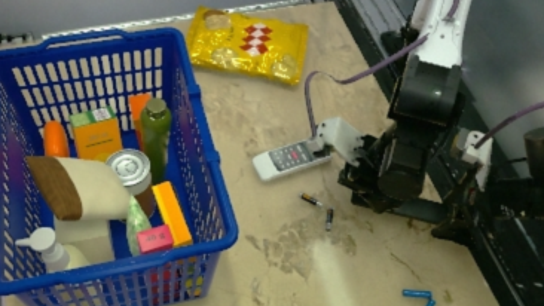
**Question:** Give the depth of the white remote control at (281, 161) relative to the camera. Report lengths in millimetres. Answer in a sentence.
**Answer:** In this image, the depth of the white remote control at (281, 161) is roughly 1053mm.

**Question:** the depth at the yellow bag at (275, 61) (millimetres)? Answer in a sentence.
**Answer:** The yellow bag at (275, 61) has a depth from the camera of 1180mm.

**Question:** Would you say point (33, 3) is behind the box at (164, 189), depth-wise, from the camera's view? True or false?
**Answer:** True.

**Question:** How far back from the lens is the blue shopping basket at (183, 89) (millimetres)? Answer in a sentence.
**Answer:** The estimated depth of the blue shopping basket at (183, 89) from the camera is 919mm.

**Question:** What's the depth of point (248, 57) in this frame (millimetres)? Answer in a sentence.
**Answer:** From where the picture was taken, point (248, 57) is about 1176mm away.

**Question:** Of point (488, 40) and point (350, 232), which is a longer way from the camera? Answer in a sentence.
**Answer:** Of the pair point (488, 40) and point (350, 232), the one farther out is point (488, 40).

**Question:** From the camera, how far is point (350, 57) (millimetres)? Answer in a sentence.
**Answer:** The range from the camera to point (350, 57) is 1250mm.

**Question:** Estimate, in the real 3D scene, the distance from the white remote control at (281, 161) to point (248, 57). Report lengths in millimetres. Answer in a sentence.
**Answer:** As the crow flies, the white remote control at (281, 161) to point (248, 57) is 239mm.

